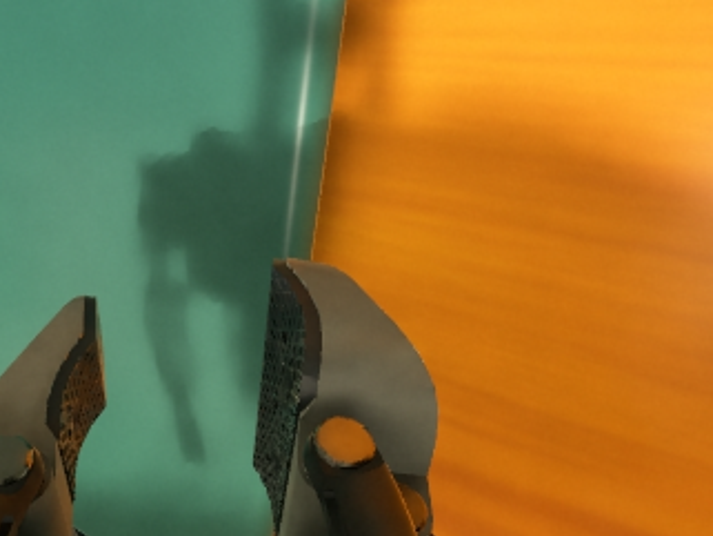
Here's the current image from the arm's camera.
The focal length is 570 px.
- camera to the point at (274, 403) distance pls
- About 0.111 meters.
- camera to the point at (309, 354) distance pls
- About 0.085 meters.
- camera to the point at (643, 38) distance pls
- About 0.145 meters.
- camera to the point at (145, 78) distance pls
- About 0.168 meters.
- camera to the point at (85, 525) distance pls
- About 0.255 meters.
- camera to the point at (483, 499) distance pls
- About 0.193 meters.
